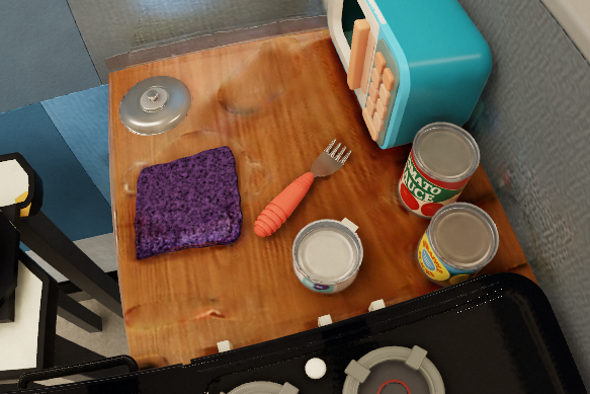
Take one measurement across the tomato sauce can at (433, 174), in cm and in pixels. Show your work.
Real span ≈ 10.3 cm
Edge pixels: (414, 214), (458, 126)
Apparent span = √((458 - 414)² + (214 - 126)²) = 98 px
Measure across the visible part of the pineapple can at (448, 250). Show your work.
Real span ≈ 8.7 cm
Edge pixels: (424, 275), (486, 213)
Apparent span = √((486 - 424)² + (275 - 213)²) = 88 px
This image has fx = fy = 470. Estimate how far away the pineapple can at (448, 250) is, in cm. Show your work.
Depth = focal length × real span / apparent span = 470 × 8.7 / 88 = 46.5 cm
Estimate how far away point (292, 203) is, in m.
0.473
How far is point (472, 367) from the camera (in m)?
0.376
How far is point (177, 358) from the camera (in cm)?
39.6
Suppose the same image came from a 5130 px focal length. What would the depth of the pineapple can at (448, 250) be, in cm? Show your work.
Depth = focal length × real span / apparent span = 5130 × 8.7 / 88 = 507.2 cm
